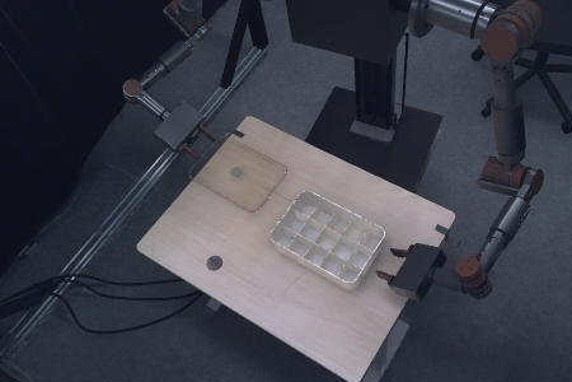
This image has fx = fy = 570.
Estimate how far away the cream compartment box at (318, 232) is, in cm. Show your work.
Physical size ≈ 30.6 cm
Endpoints: (284, 213), (372, 263)
Size in pixels = √((372 − 284)² + (263 − 213)²) = 101 px
Distance from the camera = focal length × physical size / size in pixels = 570 × 30.6 / 101 = 172.7 cm
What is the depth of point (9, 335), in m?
2.26
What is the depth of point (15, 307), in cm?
218.9
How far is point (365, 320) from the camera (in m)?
1.59
